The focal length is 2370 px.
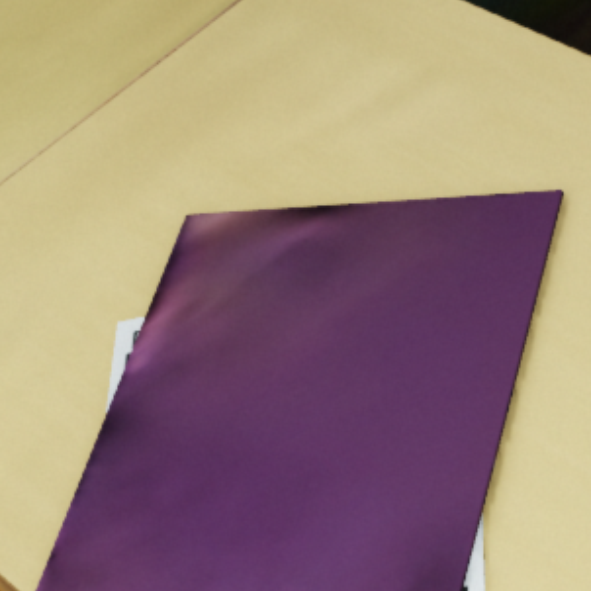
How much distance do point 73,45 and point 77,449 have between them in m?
0.38

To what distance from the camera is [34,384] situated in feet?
4.40

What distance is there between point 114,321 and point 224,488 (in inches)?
6.80

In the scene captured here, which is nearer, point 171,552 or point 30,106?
point 171,552

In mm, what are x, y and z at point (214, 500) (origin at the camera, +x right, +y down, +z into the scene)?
(-42, 105, 1219)

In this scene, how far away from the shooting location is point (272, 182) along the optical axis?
1.41 meters

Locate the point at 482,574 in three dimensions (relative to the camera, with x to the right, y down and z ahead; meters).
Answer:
(0.089, 0.133, 1.133)

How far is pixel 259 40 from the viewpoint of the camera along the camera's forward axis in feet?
4.97

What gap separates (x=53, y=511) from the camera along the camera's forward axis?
4.133 feet

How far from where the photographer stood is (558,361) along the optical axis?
4.017 ft

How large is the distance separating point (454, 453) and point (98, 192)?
14.13 inches

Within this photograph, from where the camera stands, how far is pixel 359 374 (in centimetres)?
125.4

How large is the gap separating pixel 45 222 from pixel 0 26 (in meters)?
0.23

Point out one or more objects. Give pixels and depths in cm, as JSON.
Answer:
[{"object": "purple folder", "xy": [314, 327], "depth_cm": 129.2}]

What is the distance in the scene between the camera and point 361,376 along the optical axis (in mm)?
1252

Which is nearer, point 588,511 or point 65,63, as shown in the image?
point 588,511

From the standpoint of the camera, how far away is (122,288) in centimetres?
137.8

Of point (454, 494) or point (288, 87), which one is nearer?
point (454, 494)
